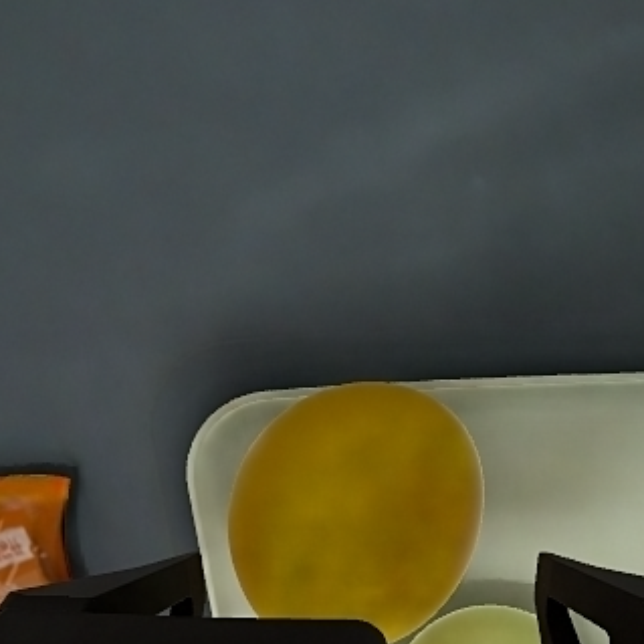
(1) Of point (x=5, y=483) and the yellow fruit at (x=392, y=542), which is a longer way from the camera?
Solution: Point (x=5, y=483)
(2) Measured from the camera, is point (x=170, y=592) farther than point (x=578, y=501)? Answer yes or no.
Solution: No
(3) For this image, is the camera closer to point (x=176, y=570) or not, when compared with point (x=471, y=455)? Answer yes or no.
Solution: Yes
(4) Estimate the camera's range to point (x=542, y=558).
Solution: Approx. 18.9 cm
(5) Estimate the camera's range to point (x=439, y=523).
Solution: Approx. 20.9 cm
(6) distance the yellow fruit at (x=392, y=542) and point (x=170, y=592)
Solution: Approx. 6.3 cm
